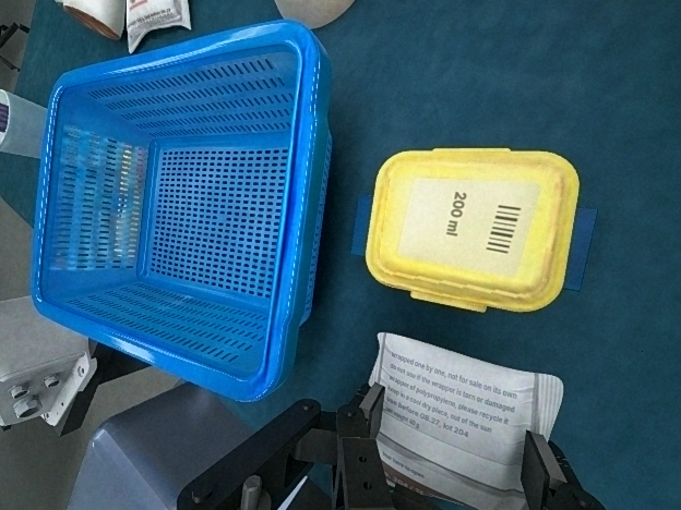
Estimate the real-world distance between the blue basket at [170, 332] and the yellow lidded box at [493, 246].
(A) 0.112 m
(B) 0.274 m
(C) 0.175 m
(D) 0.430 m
B

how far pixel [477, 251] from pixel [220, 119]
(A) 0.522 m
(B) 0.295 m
B

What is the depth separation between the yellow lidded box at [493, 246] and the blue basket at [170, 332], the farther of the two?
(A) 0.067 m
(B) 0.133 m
B

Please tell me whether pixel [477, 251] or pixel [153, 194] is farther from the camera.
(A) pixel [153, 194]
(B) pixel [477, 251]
A

